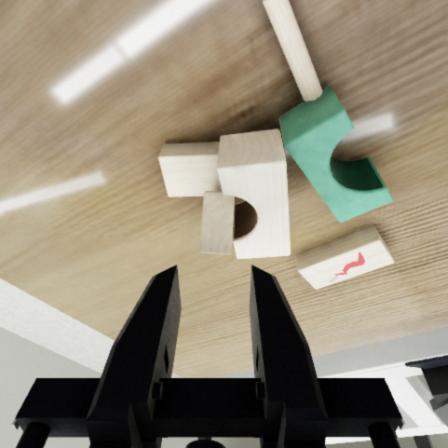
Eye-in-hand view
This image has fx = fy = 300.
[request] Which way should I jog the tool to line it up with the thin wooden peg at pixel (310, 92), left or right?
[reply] right
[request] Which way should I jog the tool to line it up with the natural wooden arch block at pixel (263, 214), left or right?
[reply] right
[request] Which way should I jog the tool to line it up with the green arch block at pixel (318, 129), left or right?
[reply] right
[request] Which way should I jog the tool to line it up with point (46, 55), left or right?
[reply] left
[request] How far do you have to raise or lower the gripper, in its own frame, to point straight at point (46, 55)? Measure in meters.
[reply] 0.082 up
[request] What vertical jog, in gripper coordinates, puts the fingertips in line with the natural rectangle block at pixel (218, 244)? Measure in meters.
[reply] 0.010 up
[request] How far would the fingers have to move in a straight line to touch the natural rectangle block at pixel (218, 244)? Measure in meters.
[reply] 0.018
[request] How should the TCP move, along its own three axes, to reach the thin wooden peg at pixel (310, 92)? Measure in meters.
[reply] 0.043 right, 0.068 up, 0.050 forward
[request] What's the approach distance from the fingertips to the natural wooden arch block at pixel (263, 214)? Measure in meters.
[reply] 0.026
